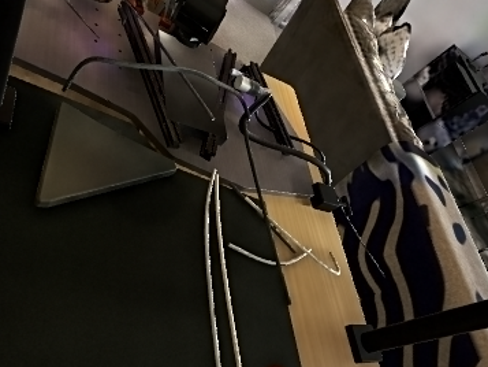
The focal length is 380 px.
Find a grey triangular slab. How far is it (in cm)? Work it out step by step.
Position in the image: (93, 145)
Edges: (46, 153), (153, 179)
Span in the image = sqrt((153 - 46)^2 + (179 - 153)^2) = 110 px
Physical span: about 14.2 cm
Distance = focal length * physical span / span in the image = 380 * 14.2 / 110 = 49.1 cm
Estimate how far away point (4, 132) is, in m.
0.45
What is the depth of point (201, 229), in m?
0.56
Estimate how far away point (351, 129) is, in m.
1.42
